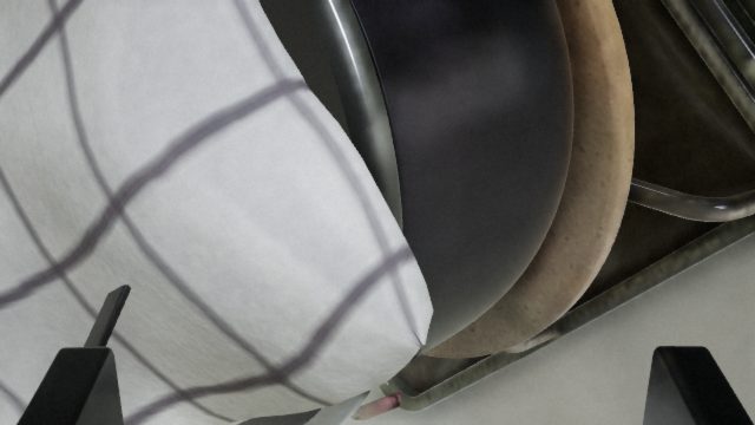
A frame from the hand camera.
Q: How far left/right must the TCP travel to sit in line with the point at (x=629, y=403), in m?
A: 0.091 meters right
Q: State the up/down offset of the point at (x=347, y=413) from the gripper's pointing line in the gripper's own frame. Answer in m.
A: 0.052 meters down
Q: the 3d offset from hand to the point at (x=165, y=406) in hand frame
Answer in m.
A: 0.047 meters left; 0.041 meters down; 0.044 meters forward
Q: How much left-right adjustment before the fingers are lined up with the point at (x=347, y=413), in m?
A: 0.008 meters left
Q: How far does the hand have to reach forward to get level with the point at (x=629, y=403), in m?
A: 0.152 meters
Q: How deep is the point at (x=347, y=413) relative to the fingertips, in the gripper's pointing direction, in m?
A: 0.056 meters
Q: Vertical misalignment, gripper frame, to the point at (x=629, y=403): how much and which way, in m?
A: 0.122 meters down
